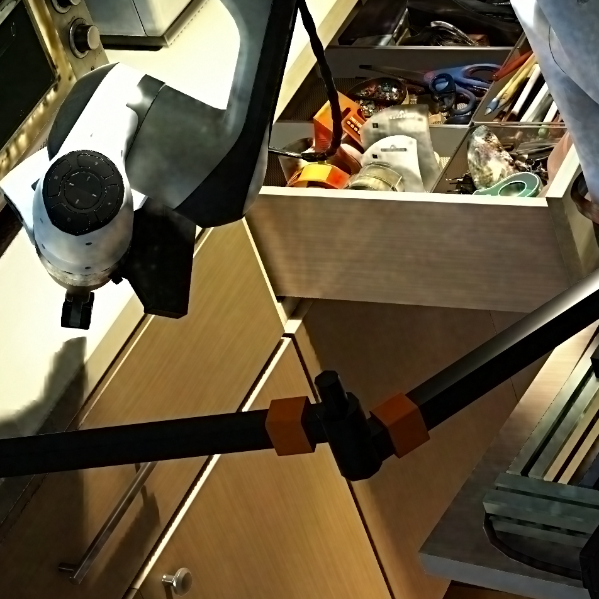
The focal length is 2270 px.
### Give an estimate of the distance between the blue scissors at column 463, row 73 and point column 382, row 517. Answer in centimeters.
Approximately 56 cm

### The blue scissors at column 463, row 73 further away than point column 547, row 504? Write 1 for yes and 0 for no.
1

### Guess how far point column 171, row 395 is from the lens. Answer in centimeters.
Approximately 239 cm

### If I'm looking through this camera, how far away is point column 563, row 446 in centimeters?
Approximately 212 cm

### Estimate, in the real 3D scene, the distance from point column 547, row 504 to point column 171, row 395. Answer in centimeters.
Approximately 50 cm

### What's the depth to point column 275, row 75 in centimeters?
Approximately 191 cm

